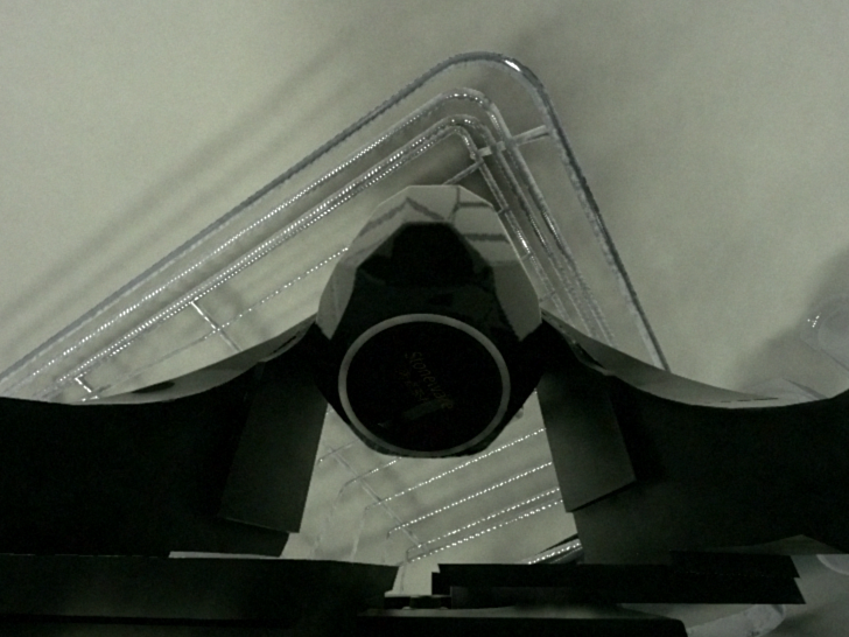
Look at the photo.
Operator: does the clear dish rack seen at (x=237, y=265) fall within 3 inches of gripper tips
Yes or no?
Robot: no
